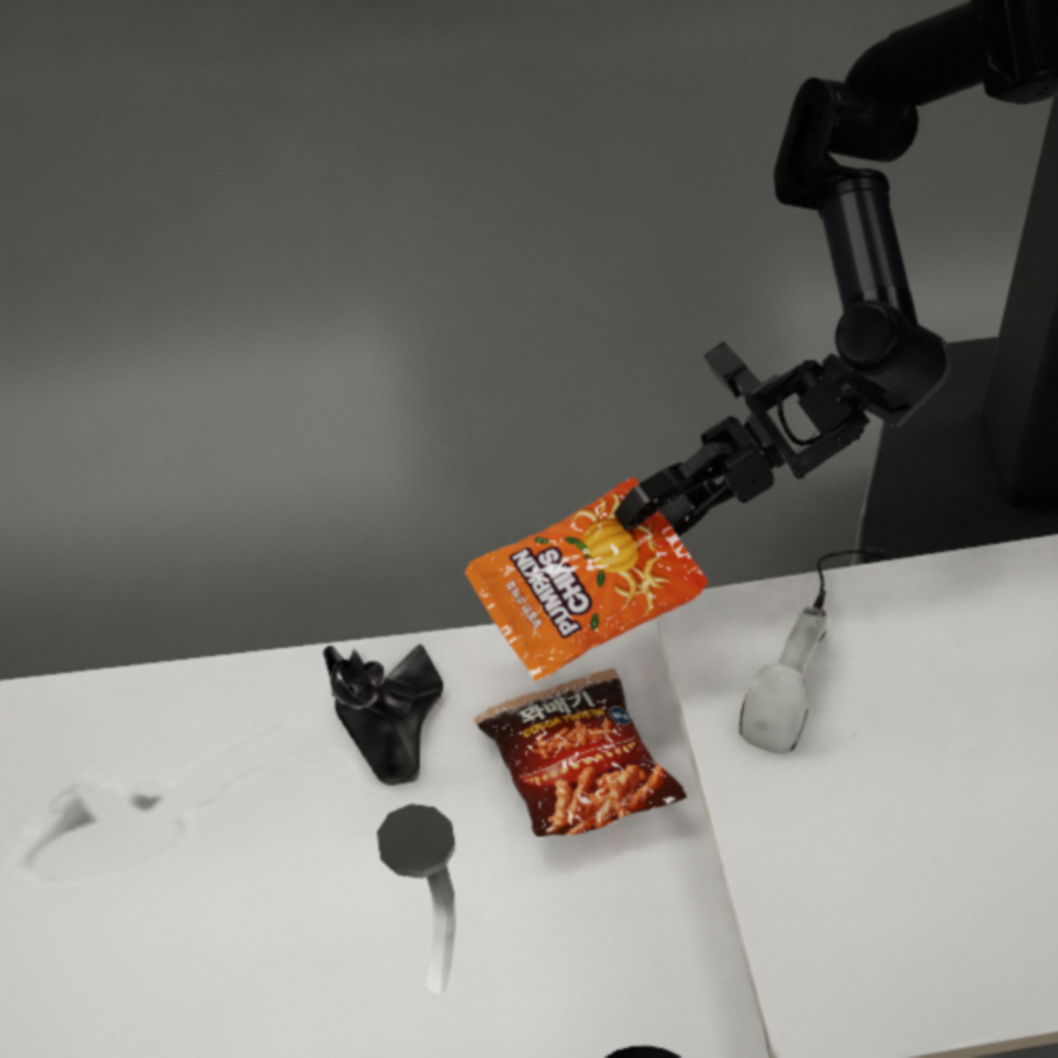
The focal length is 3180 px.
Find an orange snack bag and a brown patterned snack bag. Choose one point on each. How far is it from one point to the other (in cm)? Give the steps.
Orange snack bag: at (556, 610), depth ≈ 335.9 cm
Brown patterned snack bag: at (594, 762), depth ≈ 335.1 cm
Offset in the image plane ≈ 16.5 cm
Depth offset = 335.9 − 335.1 = 0.8 cm
Total distance = √(offset in the image plane² + depth offset²) = √(16.5² + 0.8²) = 16.5 cm
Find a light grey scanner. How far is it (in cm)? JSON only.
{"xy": [787, 703], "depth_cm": 334.9}
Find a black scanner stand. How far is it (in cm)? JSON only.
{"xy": [376, 698], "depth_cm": 331.4}
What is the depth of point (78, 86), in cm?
502.9
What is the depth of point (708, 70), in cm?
506.0
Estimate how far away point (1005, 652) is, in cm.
346.9
